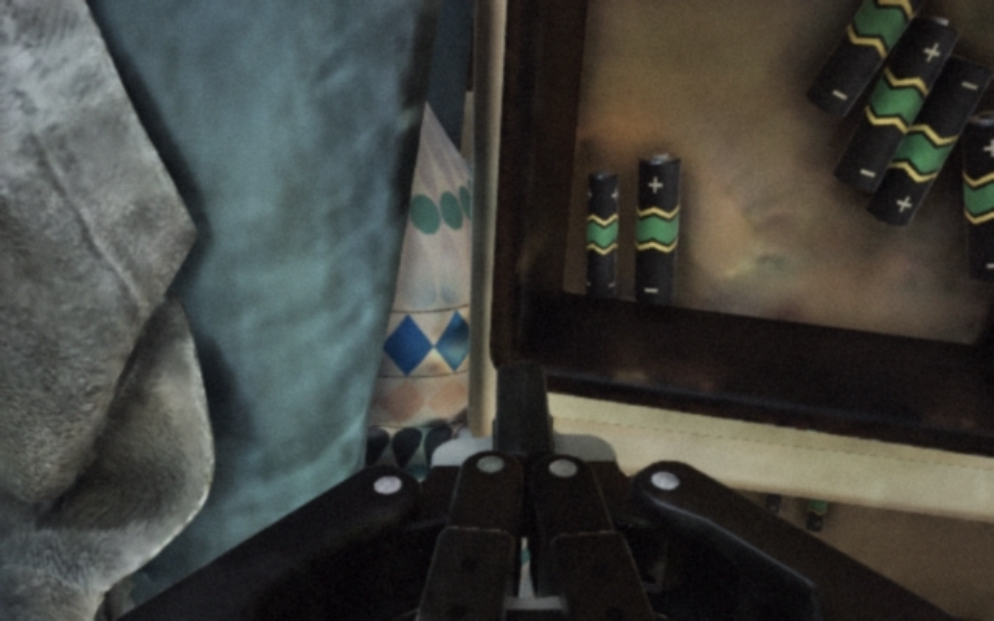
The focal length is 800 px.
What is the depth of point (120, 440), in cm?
29.8
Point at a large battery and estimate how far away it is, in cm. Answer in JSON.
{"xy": [651, 256], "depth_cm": 25.5}
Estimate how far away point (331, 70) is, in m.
0.229
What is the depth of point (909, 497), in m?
0.312
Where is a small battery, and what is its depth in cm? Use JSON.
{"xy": [600, 287], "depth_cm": 26.7}
